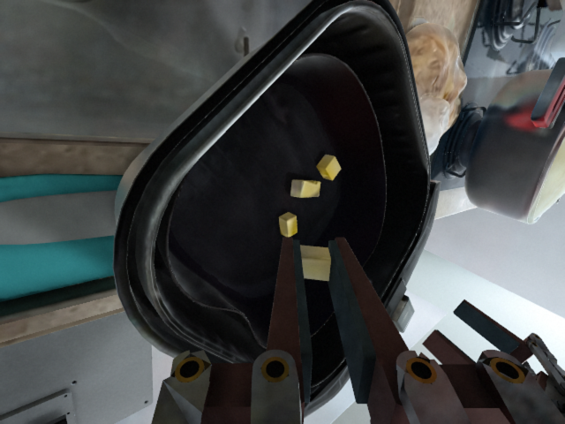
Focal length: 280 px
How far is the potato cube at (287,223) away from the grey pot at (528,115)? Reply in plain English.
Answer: The distance separating the potato cube at (287,223) and the grey pot at (528,115) is roughly 0.386 metres.
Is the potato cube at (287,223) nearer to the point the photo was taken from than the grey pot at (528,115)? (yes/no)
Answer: yes
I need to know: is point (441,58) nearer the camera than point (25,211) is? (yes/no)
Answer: no
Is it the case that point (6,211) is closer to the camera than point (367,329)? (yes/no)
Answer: no
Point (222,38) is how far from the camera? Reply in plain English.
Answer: From the viewpoint of this photo, point (222,38) is 0.358 metres away.
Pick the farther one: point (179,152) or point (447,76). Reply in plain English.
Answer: Of point (179,152) and point (447,76), the one sitting further away is point (447,76).
